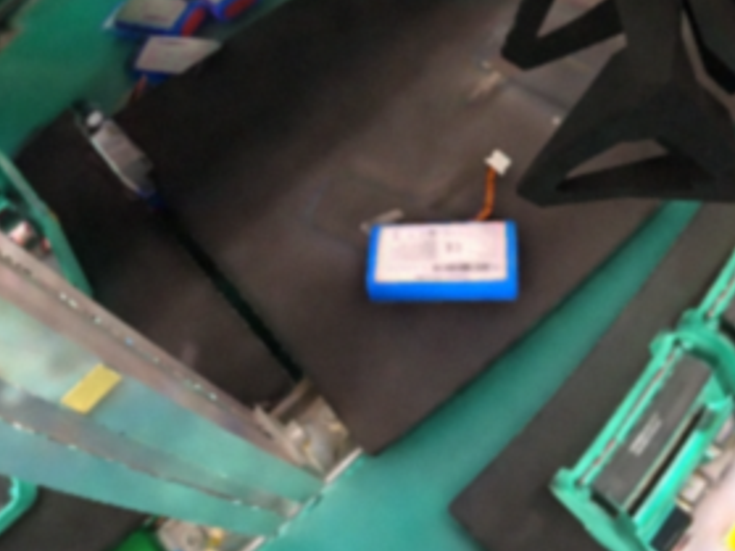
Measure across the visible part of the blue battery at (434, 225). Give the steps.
Physical span ≈ 6.2 cm
Edge pixels: (382, 225), (515, 225)
Span in the image = 515 − 382 = 133 px
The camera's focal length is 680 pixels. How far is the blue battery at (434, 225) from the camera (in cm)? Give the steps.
Depth = focal length × physical span ÷ span in the image = 680 × 6.2 ÷ 133 = 31.7 cm
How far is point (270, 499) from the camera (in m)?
0.28
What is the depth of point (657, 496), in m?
0.21
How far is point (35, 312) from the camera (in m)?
0.13
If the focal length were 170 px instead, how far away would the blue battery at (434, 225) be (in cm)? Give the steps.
Depth = focal length × physical span ÷ span in the image = 170 × 6.2 ÷ 133 = 7.9 cm
